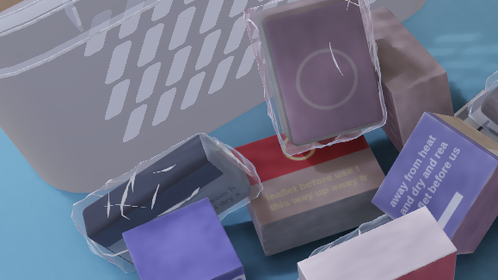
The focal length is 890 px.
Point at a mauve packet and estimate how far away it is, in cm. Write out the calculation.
Location: (332, 39)
Opposite edges: (262, 82), (376, 53)
Size in pixels = √((376 - 262)² + (82 - 53)²) = 118 px
Physical size ≈ 4.6 cm
Distance = focal length × physical size / size in pixels = 890 × 4.6 / 118 = 34.7 cm
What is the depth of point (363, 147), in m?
0.369
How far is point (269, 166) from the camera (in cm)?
36.9
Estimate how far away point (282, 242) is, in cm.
36.3
